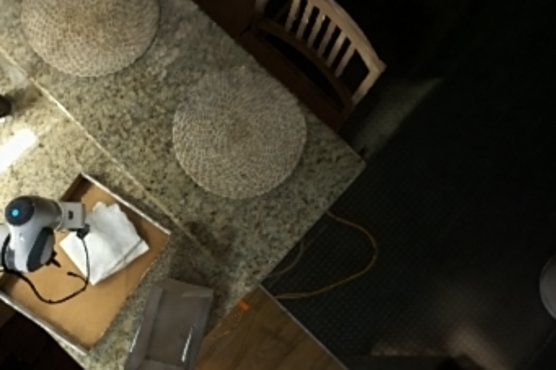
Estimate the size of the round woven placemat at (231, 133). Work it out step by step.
True size ≈ 37.5 cm
Edges: (173, 133), (304, 133)
Size in pixels = 304 − 173 = 131 px
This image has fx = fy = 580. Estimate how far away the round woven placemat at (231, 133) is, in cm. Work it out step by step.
Depth = focal length × true size / size in pixels = 580 × 37.5 / 131 = 166.0 cm
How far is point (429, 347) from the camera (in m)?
2.57
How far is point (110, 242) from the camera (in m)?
1.68
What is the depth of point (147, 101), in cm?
167.2
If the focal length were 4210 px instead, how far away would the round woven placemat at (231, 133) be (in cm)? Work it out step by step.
Depth = focal length × true size / size in pixels = 4210 × 37.5 / 131 = 1205.2 cm
